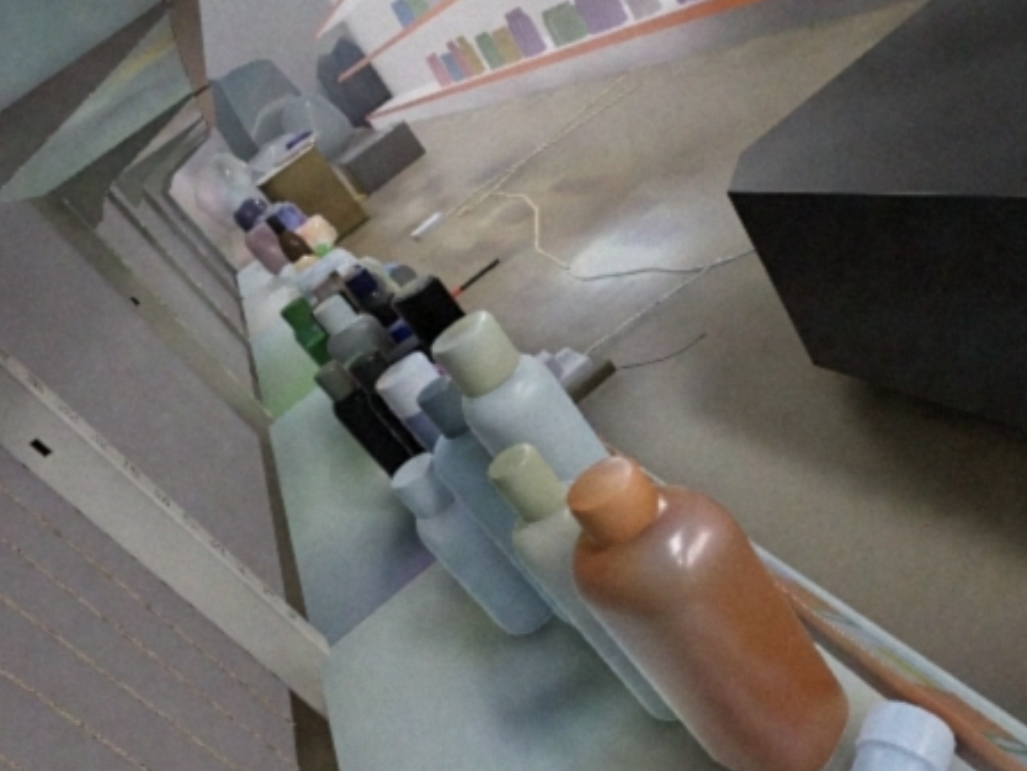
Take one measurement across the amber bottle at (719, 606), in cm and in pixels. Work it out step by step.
Actual span ≈ 8.6 cm
Edges: (641, 672), (765, 569)
Apparent span = sqrt((765 - 641)^2 + (672 - 569)^2) = 161 px
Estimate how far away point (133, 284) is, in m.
1.46
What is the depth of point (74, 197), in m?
1.39
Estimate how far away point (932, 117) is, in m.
0.66
